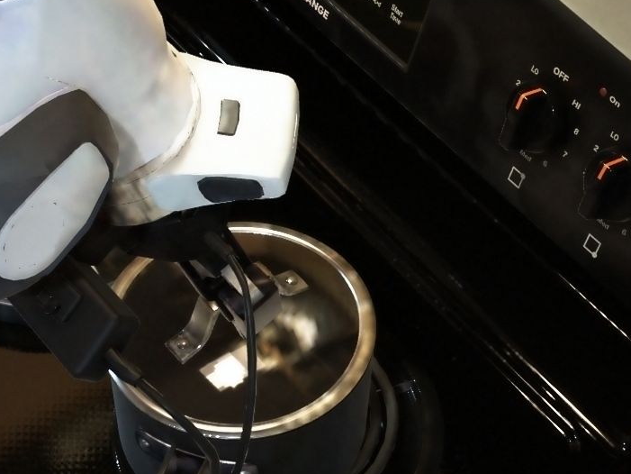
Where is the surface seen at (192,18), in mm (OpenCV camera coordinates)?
(-110, -194, 1333)

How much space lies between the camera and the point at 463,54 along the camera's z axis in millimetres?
1007

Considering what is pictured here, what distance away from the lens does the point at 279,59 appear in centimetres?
124.2

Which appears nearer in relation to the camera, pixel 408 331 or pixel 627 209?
pixel 627 209

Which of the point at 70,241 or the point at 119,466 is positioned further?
the point at 119,466

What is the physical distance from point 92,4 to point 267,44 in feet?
2.008

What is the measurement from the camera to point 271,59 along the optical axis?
1.252 m

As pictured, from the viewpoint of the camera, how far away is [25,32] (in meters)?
0.627

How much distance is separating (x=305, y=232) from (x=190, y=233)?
0.392 metres

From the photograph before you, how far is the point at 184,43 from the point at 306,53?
0.165 metres

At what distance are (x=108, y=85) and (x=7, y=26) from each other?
62mm

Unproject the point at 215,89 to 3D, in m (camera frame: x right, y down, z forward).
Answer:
(-0.050, -0.074, 0.755)

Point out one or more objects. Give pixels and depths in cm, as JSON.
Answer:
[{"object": "stove knob", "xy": [533, 111], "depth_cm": 94.4}]

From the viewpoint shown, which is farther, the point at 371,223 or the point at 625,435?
the point at 371,223

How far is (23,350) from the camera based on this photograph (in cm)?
110.1

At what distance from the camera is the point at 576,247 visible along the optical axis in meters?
0.968

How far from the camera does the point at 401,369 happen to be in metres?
1.103

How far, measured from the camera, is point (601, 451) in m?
1.052
